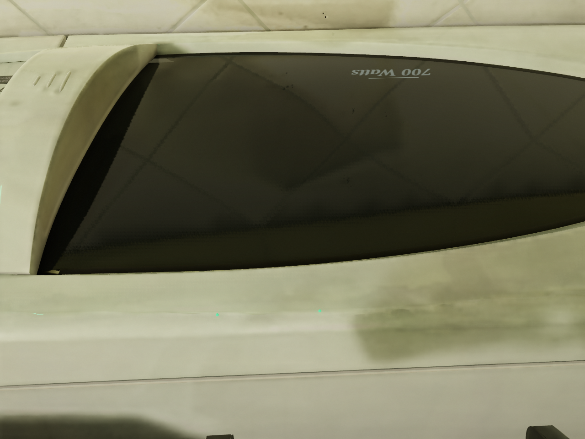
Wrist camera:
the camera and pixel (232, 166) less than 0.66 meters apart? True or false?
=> true
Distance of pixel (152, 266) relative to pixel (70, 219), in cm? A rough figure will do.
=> Looks like 5 centimeters.
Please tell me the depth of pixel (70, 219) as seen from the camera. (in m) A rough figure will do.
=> Around 0.26 meters.
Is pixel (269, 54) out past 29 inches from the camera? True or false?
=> false
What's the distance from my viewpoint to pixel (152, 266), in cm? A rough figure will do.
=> Roughly 24 centimeters from the viewpoint.
